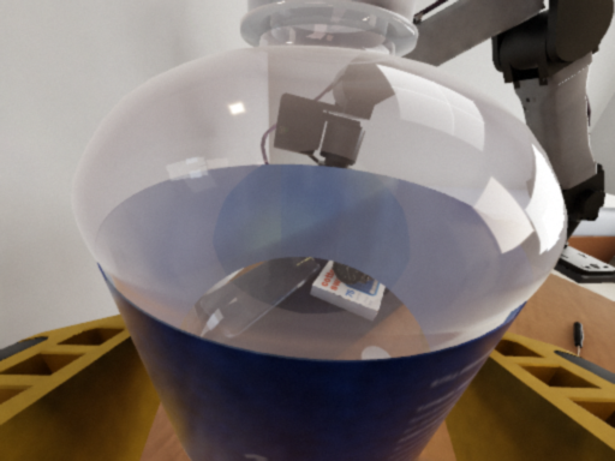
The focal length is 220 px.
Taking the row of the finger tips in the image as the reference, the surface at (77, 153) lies above it.
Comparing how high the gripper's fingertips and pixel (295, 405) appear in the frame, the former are higher.
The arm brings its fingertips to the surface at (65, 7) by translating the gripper 126mm to the left, 126mm up and 86mm forward.
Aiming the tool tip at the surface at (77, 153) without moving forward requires 128mm to the left and 56mm up.
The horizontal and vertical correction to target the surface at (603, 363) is 313mm to the right and 157mm down.
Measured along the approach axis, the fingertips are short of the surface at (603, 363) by 89mm.
